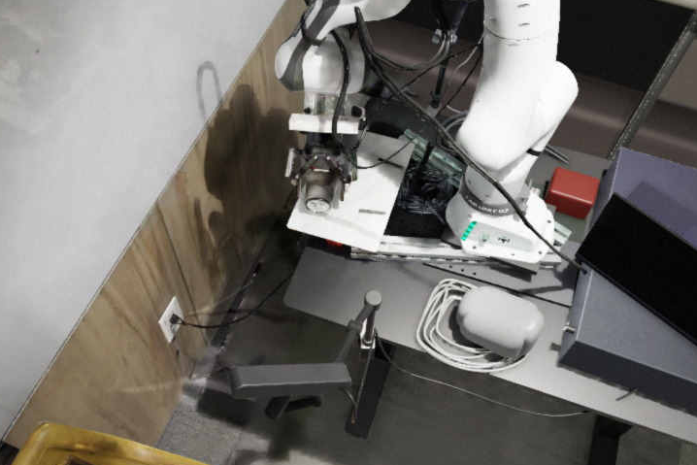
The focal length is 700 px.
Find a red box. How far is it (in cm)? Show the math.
Pixel: (565, 190)
Edge pixels: (547, 186), (594, 200)
Size in the image = sqrt((594 - 547)^2 + (200 - 186)^2) = 49 px
Actual size ≈ 10.0 cm
Depth = focal length * actual size / size in the image = 700 * 10.0 / 49 = 142.9 cm
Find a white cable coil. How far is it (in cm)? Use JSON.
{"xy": [454, 361], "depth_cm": 138.4}
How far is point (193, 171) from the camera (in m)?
1.73
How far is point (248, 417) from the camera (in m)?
2.23
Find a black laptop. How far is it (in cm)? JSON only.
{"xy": [696, 297], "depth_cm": 119.2}
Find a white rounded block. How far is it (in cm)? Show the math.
Pixel: (477, 310)
Edge pixels: (460, 301), (537, 339)
Size in the image = sqrt((537 - 460)^2 + (339 - 301)^2) = 86 px
Actual size ≈ 15.9 cm
Depth = focal length * actual size / size in the image = 700 * 15.9 / 86 = 129.4 cm
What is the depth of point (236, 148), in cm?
195.9
